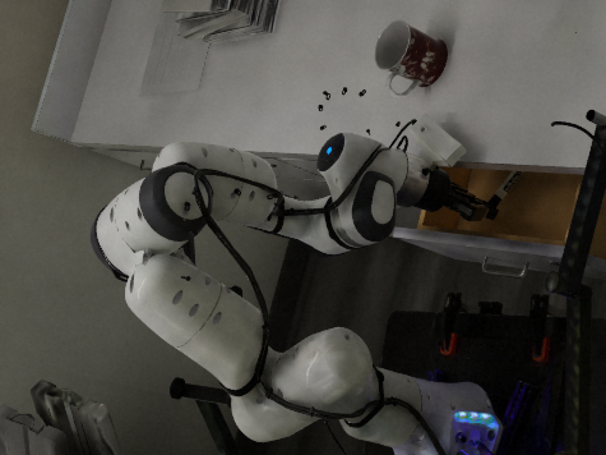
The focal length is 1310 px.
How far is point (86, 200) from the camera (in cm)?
346.4
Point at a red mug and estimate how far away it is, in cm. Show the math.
Position in the image: (430, 60)
Edge pixels: (375, 47), (438, 78)
Size in the image = sqrt((438 - 375)^2 + (78 - 47)^2) = 70 px
Actual size ≈ 12.5 cm
Distance from the camera = focal length * actual size / size in the image = 1310 * 12.5 / 70 = 233.9 cm
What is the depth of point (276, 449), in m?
3.83
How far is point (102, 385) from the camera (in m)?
3.53
